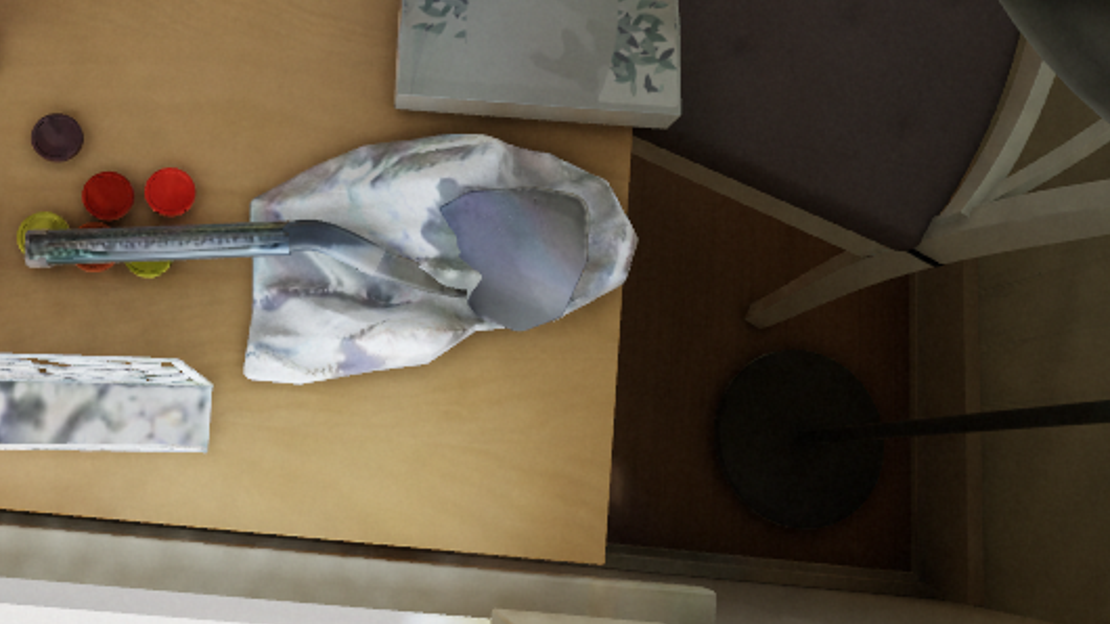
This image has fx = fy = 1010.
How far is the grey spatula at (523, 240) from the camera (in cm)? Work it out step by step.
Real size ≈ 8.5 cm
Edges: (508, 188), (546, 321)
Size in the image = √((546 − 508)² + (321 − 188)²) = 138 px
Depth = focal length × real size / size in the image = 1010 × 8.5 / 138 = 62.2 cm
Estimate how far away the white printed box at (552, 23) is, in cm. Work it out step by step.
Real size ≈ 19.1 cm
Edges: (400, 12), (680, 33)
Size in the image = √((680 − 400)² + (33 − 12)²) = 281 px
Depth = focal length × real size / size in the image = 1010 × 19.1 / 281 = 68.7 cm
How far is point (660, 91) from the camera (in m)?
0.673
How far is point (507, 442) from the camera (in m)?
0.638
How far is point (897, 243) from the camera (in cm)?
100.0
